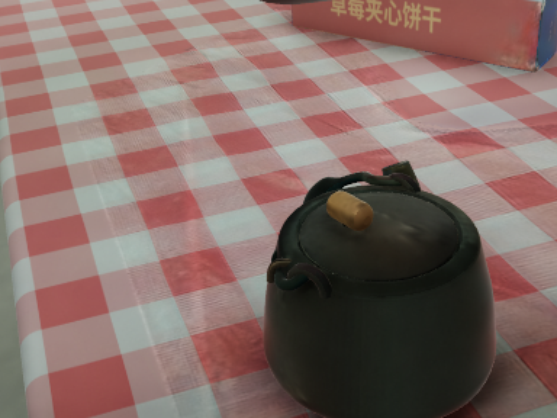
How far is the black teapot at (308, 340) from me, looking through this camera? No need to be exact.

29 centimetres

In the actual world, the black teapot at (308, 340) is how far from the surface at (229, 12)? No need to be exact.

49 centimetres

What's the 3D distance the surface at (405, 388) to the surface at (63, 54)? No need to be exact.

47 centimetres

